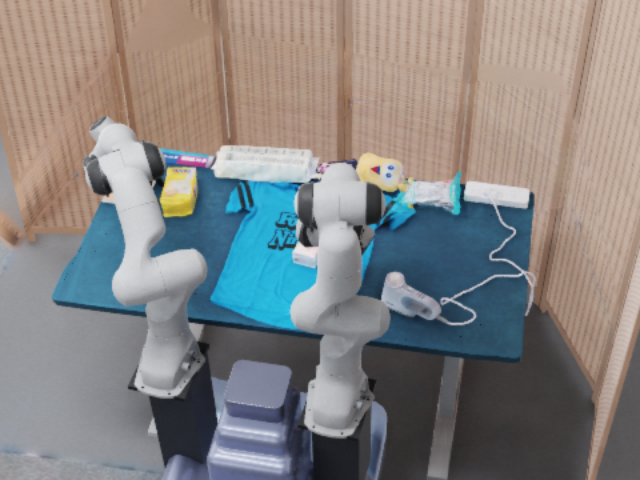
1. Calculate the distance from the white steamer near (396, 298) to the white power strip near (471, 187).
0.56 m
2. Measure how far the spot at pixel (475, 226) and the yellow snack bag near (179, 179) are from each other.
0.97 m
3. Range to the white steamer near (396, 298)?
3.28 m
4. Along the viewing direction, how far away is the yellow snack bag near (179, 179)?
3.63 m
